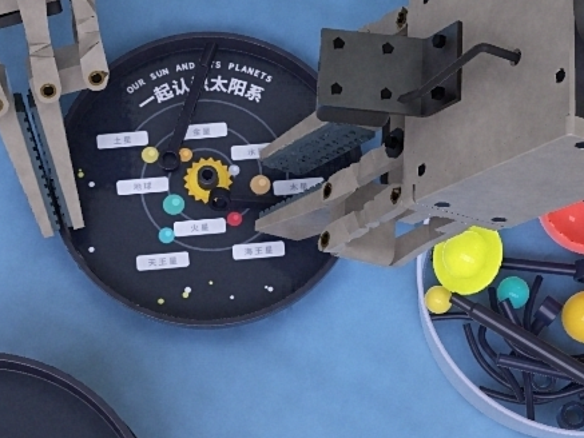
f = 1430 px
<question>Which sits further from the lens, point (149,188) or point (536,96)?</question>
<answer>point (149,188)</answer>
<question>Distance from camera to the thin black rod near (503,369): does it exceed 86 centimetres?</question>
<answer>nope</answer>
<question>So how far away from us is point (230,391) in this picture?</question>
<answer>approximately 56.6 centimetres</answer>
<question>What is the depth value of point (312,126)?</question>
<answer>approximately 54.3 centimetres</answer>
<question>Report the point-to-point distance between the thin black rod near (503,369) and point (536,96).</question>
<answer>approximately 17.9 centimetres</answer>
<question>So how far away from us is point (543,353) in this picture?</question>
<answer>approximately 55.2 centimetres</answer>
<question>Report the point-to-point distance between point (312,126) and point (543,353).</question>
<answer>approximately 12.6 centimetres</answer>
